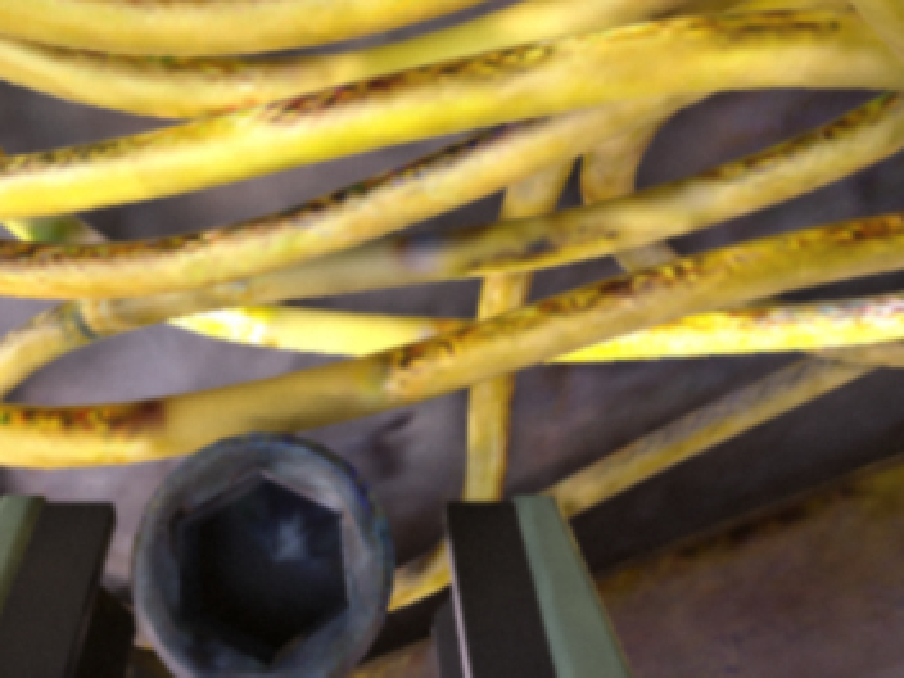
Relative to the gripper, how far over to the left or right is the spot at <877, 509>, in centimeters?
Looks like 7.4 cm right.
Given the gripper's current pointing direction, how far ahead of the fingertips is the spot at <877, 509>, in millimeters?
Around 11 mm to go.
